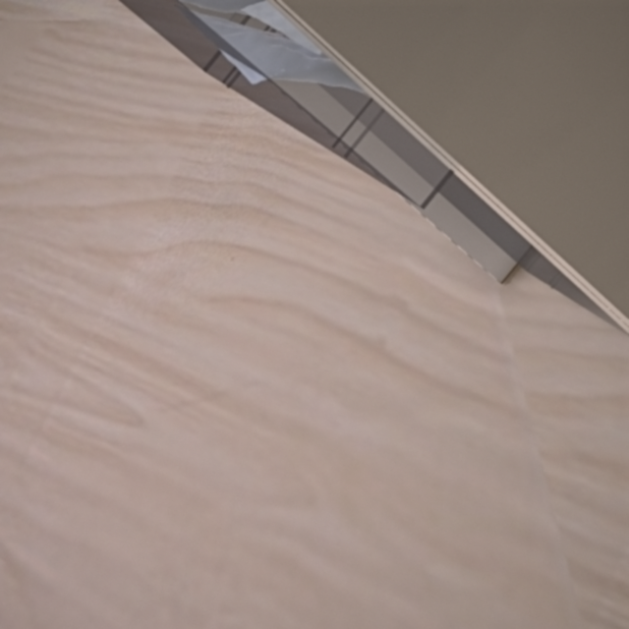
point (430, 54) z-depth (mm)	538
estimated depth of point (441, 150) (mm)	552
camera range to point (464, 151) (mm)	550
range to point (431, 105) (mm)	542
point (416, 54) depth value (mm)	536
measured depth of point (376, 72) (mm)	533
